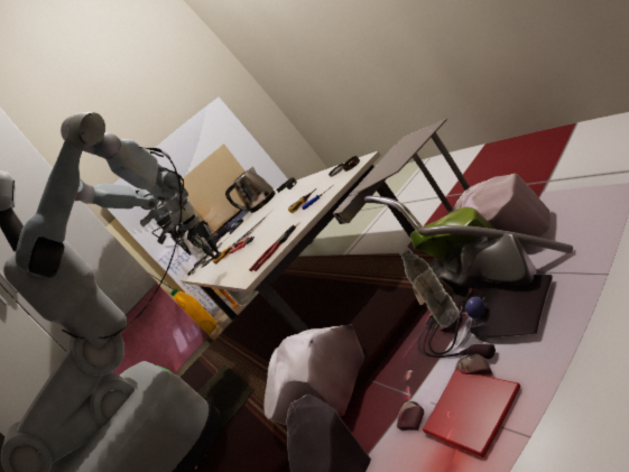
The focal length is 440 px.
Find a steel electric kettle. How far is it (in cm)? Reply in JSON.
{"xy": [256, 185], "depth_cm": 192.1}
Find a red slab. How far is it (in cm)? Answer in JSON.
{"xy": [481, 418], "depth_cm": 72.2}
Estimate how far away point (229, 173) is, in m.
2.05
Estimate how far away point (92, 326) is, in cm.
117.0
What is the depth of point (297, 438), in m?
0.88
